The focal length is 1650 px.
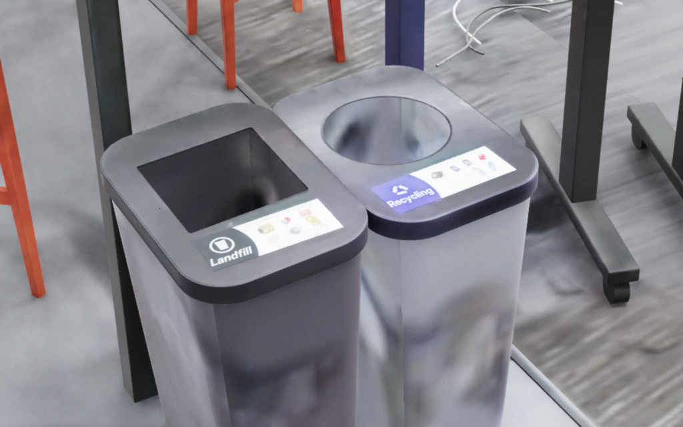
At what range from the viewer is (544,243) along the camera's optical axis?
123.82 inches

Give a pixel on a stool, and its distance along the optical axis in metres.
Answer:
(227, 22), 3.546 metres

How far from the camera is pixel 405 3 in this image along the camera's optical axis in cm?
264.2

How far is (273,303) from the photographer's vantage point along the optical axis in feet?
7.355

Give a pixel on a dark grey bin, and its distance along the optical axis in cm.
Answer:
(238,245), 224.3 cm

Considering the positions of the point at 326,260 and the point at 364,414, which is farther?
the point at 364,414

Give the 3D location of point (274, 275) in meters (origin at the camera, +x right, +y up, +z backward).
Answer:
(-0.089, -0.082, -2.199)

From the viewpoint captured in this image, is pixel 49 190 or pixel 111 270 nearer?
pixel 111 270

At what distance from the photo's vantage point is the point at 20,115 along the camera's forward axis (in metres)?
3.563

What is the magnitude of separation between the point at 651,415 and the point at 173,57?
1523 millimetres

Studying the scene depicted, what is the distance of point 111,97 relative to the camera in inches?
96.48

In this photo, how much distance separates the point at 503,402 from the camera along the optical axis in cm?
264.2

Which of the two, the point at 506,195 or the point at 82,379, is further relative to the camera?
the point at 82,379

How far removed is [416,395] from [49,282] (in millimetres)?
886

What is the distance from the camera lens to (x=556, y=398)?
278.0 cm

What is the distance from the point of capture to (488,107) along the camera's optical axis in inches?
139.75

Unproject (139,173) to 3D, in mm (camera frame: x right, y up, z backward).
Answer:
(-292, 57, -2383)

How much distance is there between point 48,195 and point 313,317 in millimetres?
1164

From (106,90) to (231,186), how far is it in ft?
0.888
